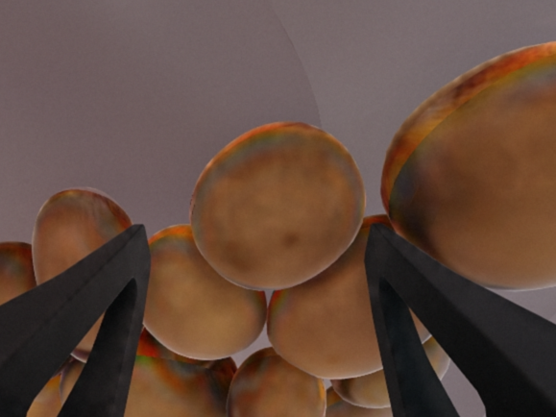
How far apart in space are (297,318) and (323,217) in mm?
50

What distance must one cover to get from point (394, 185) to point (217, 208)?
0.166 ft

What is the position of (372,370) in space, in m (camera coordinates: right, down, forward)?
(0.035, 0.060, 0.158)

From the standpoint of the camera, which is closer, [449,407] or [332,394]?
[449,407]

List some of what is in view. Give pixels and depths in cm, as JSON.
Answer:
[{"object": "potato", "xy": [284, 217], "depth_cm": 11.5}]

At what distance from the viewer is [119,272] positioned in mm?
94

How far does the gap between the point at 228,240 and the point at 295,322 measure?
5.0cm

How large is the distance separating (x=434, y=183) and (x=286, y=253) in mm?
44

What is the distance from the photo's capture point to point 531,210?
0.101 meters

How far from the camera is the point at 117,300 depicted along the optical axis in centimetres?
10.5

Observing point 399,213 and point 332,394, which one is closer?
point 399,213

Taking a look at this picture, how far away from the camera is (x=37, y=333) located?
0.062 meters

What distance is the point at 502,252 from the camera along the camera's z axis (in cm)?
11.0

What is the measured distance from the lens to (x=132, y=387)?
0.165 metres

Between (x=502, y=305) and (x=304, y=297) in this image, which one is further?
(x=304, y=297)

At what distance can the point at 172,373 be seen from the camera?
0.171 m

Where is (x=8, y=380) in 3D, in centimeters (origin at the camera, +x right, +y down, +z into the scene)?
(-3.5, 2.3, 5.6)

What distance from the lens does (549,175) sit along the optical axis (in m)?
0.097
